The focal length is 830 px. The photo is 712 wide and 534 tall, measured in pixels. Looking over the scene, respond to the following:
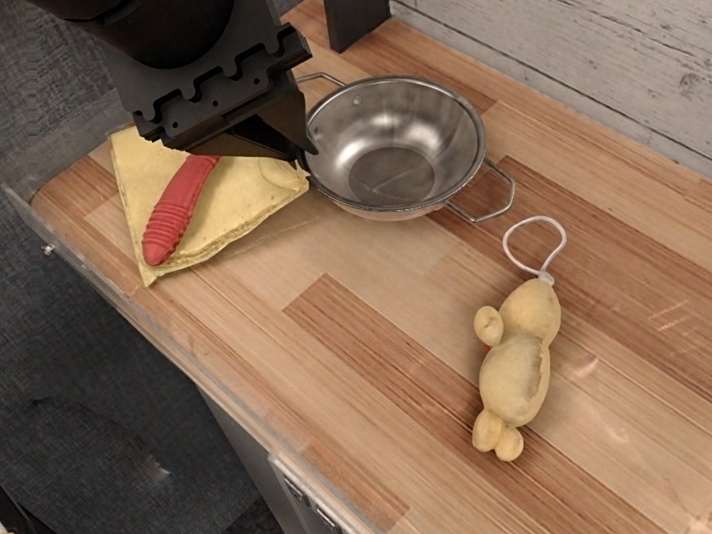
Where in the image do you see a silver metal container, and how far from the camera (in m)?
(396, 171), 0.458 m

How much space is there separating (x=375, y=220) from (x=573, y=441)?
157 mm

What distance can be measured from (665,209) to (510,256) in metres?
0.098

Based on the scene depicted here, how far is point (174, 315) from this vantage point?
1.386 feet

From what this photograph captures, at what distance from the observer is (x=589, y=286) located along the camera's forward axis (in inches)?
15.77

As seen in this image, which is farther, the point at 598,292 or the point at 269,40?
the point at 598,292

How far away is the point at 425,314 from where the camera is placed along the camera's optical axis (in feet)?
1.323

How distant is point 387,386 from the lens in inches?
15.05

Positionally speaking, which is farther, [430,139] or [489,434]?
[430,139]

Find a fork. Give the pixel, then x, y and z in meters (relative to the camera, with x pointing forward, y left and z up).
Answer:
(180,209), at (0.436, 0.091, 0.030)

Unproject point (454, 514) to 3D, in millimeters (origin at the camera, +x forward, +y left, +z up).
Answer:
(342, -41, -103)

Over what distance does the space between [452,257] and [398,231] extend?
33 mm

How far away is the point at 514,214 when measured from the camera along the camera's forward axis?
433mm

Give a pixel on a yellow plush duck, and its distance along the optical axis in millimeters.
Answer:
(531,324), 358 millimeters

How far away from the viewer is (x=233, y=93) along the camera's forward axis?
0.342 m

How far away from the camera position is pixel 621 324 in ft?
1.266

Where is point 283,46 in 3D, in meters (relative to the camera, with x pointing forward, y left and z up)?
(0.335, 0.029, 0.087)

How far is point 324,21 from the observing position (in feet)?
1.807

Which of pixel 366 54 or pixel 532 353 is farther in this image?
pixel 366 54

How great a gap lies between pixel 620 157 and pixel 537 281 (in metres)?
0.120
